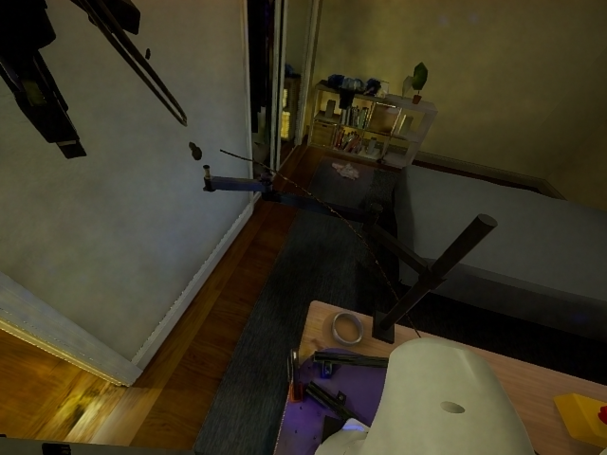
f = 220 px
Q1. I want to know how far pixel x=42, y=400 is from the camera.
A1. 0.993 m.

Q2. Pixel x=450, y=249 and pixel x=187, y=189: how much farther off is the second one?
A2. 0.689 m.

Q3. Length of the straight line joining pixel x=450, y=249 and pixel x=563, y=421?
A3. 0.578 m.

